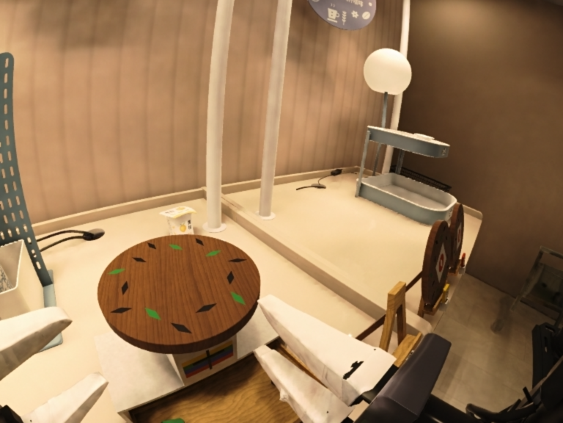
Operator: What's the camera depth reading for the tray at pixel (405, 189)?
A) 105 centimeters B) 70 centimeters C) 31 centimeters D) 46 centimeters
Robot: A
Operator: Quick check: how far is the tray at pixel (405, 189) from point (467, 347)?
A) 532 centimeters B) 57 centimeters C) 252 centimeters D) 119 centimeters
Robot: D
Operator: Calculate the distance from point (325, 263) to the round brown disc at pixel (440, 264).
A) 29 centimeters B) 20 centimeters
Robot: B
